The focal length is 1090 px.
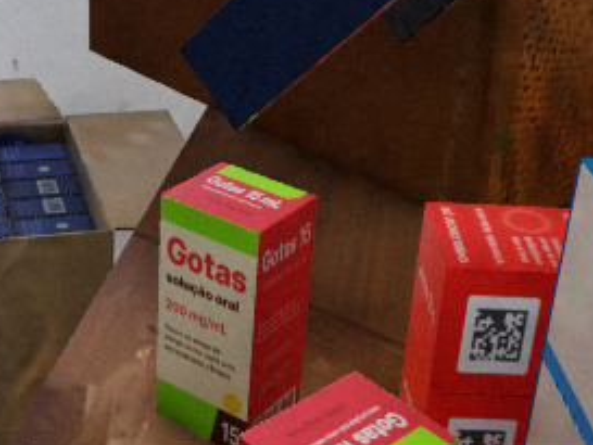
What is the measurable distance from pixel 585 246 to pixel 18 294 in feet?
2.945

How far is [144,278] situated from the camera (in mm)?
472

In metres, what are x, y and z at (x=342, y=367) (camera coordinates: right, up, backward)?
(0.017, -0.056, -0.426)

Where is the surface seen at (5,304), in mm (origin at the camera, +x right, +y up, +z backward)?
(-283, -80, -1066)

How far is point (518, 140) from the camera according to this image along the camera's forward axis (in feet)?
1.665

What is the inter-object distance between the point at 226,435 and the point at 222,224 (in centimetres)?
7.9

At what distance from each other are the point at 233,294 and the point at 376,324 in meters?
0.119

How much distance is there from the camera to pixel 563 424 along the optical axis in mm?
246

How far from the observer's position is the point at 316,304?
46.4cm

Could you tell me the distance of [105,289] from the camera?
462 mm

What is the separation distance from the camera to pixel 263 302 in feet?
1.150

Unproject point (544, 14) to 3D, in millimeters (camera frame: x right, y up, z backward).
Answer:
(111, 93, -485)

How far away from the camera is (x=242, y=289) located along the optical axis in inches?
13.64

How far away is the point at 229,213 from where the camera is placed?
343 millimetres

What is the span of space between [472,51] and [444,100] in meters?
0.031

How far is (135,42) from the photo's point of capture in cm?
67.4

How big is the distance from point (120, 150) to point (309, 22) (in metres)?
0.938
